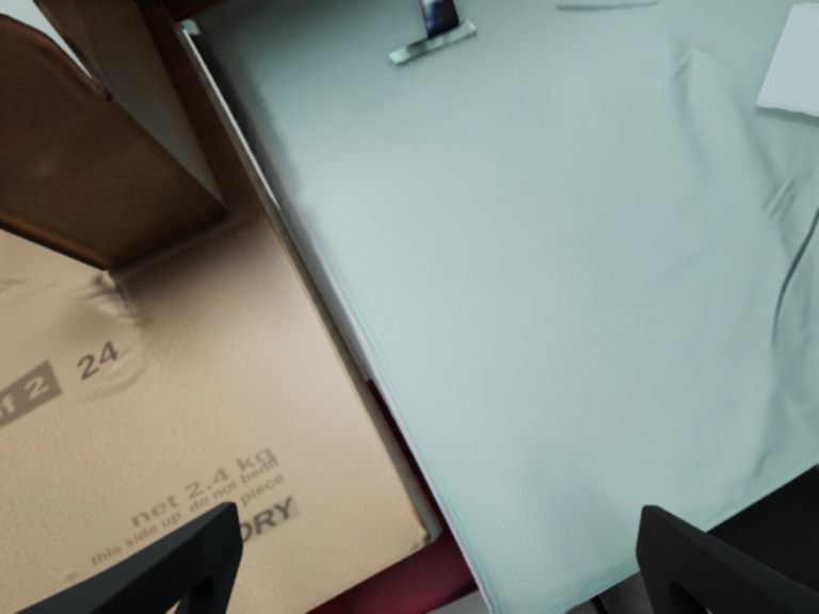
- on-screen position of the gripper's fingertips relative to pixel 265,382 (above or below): below
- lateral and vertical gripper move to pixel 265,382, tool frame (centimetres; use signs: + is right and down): -11.6, 7.6
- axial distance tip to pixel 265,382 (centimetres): 21.6
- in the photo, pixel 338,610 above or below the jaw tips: below
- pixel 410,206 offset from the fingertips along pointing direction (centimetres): 32.8
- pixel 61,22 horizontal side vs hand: left
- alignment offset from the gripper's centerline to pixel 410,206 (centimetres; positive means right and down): -1.8, -3.4
